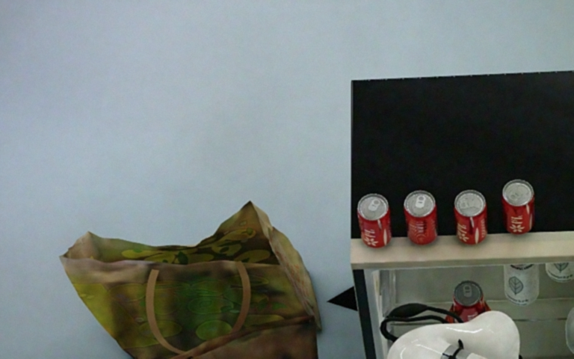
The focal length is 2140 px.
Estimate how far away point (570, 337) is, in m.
3.81
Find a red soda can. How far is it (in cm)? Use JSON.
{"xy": [369, 214], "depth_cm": 369.3}
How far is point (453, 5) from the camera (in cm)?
503.6
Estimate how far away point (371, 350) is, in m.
4.04
